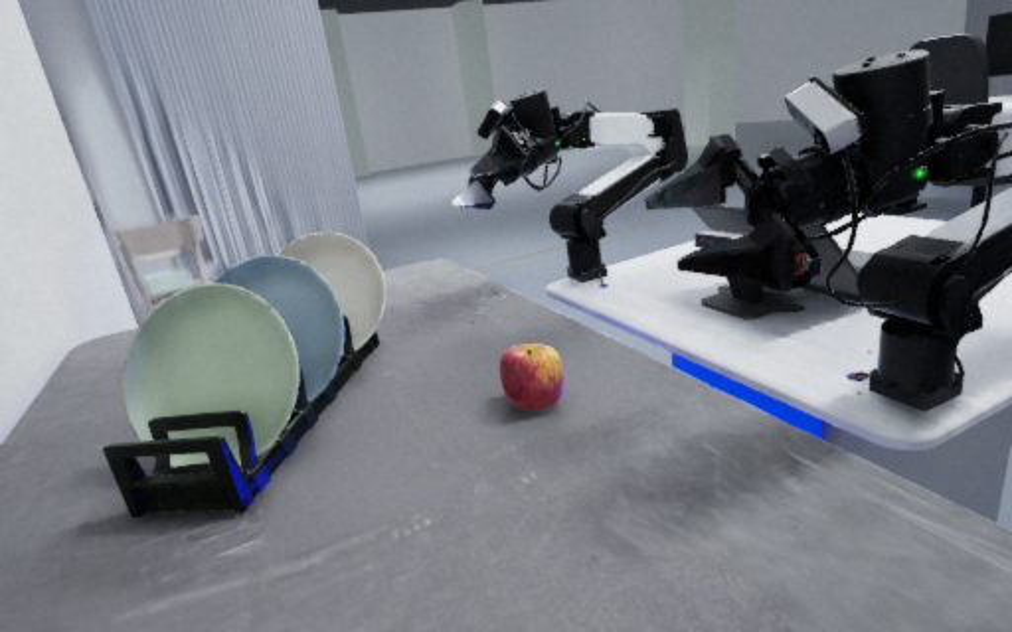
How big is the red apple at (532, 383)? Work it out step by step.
Physical size ≈ 7.6 cm
Endpoints: (532, 343), (532, 410)
Size in the image = 410 - 343 = 67 px
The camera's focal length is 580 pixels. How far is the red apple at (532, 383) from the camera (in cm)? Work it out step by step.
Distance = focal length * physical size / size in the image = 580 * 7.6 / 67 = 65.8 cm
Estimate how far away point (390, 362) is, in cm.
82.9
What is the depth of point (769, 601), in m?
0.371
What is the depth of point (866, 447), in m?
0.807
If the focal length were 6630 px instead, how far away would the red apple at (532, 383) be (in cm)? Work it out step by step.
Distance = focal length * physical size / size in the image = 6630 * 7.6 / 67 = 752.1 cm
